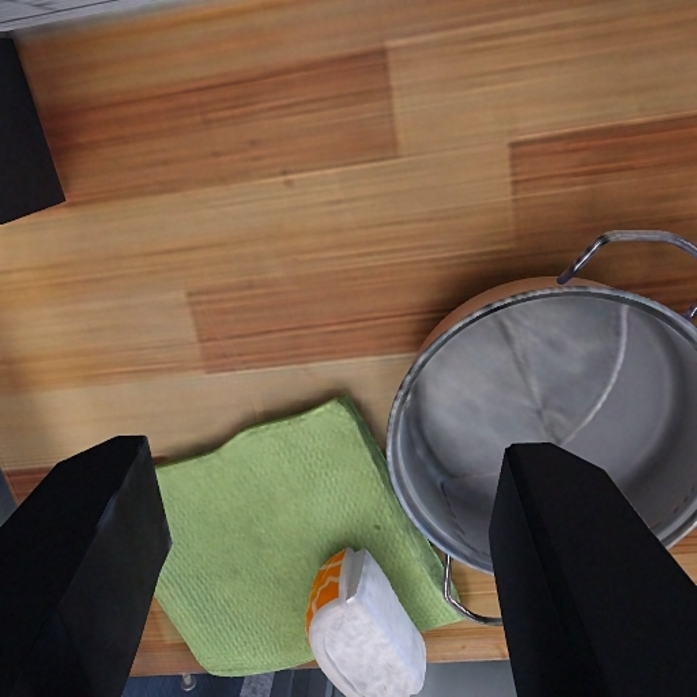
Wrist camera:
> If I'm looking through this camera, how far away is the surface at (654, 602)?
0.07m.
> If I'm looking through this camera, how far away is the toy sushi near (368, 654)?
0.21m.
> If I'm looking through this camera, how far away is the surface at (128, 448)?
0.09m.
> If I'm looking through this camera, how far away is the surface at (147, 492)?
0.09m.
> If I'm looking through this camera, how far away is the surface at (146, 501)?
0.09m.
> If I'm looking through this camera, how far away is the surface at (621, 501)?
0.08m.
> Depth to the surface at (395, 579), please.
0.23m, roughly.
> I need to know: is the surface at (530, 406) over 0.12m from the camera?
Yes.
